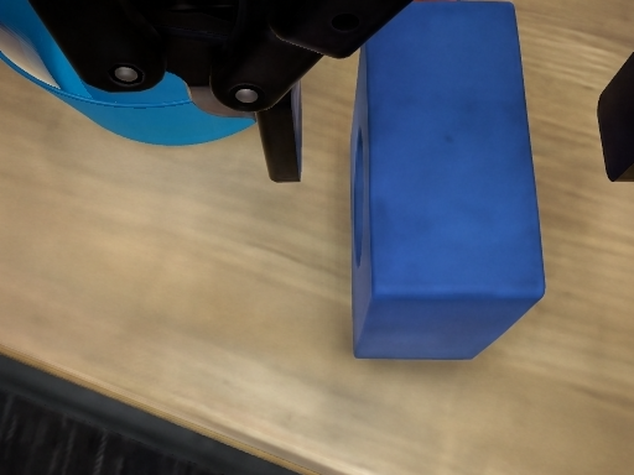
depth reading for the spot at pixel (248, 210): 23cm
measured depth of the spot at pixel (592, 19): 26cm
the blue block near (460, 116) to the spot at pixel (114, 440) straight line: 112cm
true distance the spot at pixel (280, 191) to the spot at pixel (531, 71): 10cm
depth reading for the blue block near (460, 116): 16cm
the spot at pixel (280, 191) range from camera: 24cm
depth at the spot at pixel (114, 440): 115cm
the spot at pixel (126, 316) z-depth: 22cm
